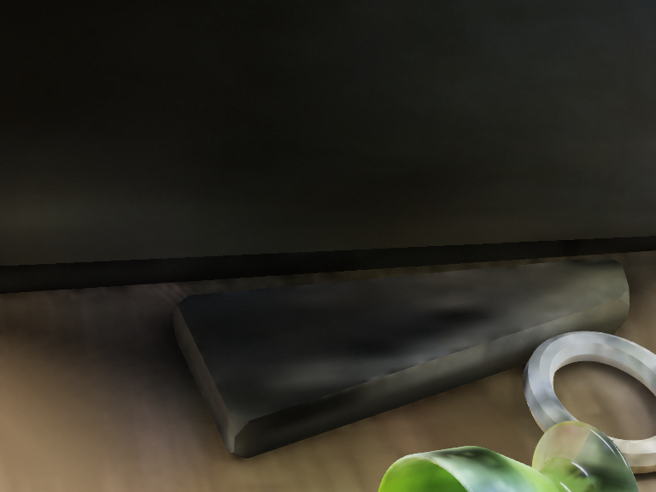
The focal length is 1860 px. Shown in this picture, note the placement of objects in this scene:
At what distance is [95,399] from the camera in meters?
0.586

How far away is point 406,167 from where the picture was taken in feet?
1.971

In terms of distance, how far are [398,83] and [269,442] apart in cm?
11.5

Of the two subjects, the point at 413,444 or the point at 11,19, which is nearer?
the point at 11,19

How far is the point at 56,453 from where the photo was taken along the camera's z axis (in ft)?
1.837

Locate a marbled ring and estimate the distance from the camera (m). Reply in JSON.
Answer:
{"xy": [539, 367], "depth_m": 0.595}

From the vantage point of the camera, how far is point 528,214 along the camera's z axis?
0.645m

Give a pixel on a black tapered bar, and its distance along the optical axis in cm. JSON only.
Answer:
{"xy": [306, 353], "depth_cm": 58.9}

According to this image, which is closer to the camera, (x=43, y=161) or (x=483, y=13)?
(x=483, y=13)

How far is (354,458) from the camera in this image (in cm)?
56.5

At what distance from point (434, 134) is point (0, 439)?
0.163 meters

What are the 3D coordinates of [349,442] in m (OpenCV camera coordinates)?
(0.007, 0.060, 0.573)

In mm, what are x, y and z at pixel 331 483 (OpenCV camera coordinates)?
(1, 70, 554)

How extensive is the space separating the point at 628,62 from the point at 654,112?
0.118 feet

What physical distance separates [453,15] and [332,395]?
0.125m

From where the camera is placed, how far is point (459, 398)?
597mm

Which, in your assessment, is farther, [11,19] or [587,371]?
[587,371]

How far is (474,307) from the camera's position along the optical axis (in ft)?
2.031

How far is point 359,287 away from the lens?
627 millimetres
